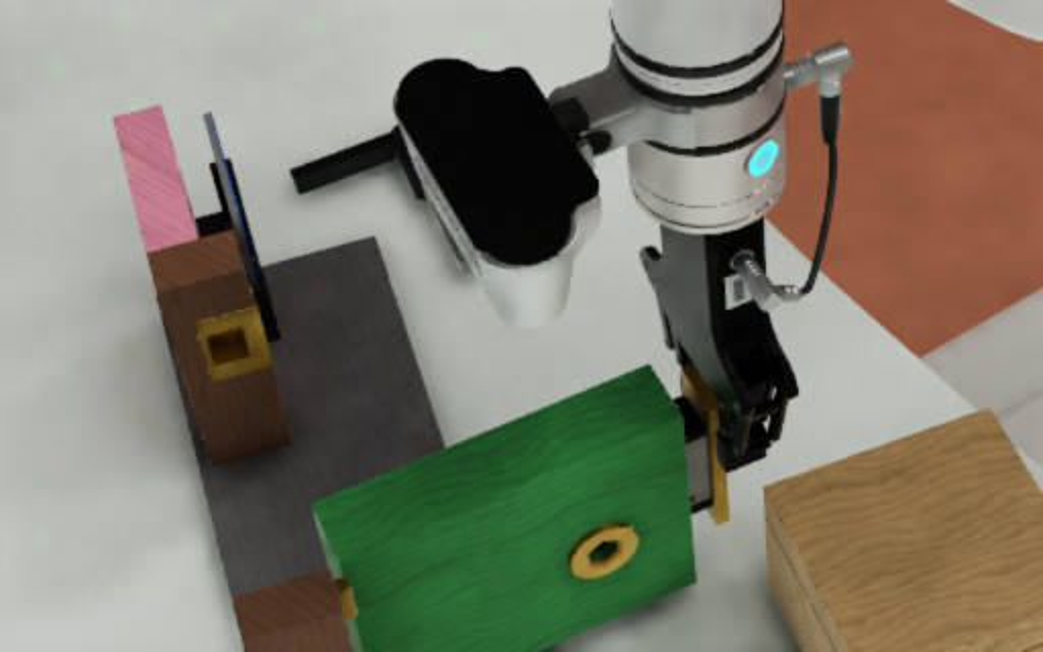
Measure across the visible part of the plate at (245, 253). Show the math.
True size ≈ 7.9 cm
Edges: (206, 112), (254, 285)
Size in pixels = √((254 - 206)² + (285 - 112)²) = 180 px
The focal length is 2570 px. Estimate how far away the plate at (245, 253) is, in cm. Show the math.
Distance = focal length · true size / size in pixels = 2570 · 7.9 / 180 = 112.8 cm
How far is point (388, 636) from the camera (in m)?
1.012
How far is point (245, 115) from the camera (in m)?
1.302
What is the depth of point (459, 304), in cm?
120.8
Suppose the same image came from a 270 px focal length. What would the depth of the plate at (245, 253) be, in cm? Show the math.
Distance = focal length · true size / size in pixels = 270 · 7.9 / 180 = 11.8 cm
